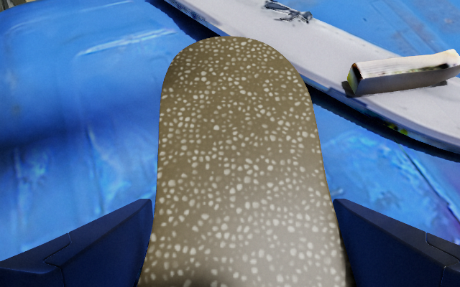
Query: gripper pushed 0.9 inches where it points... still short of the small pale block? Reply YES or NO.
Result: YES.
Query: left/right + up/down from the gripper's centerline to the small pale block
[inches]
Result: 3.6 inches to the right; 2.0 inches up.
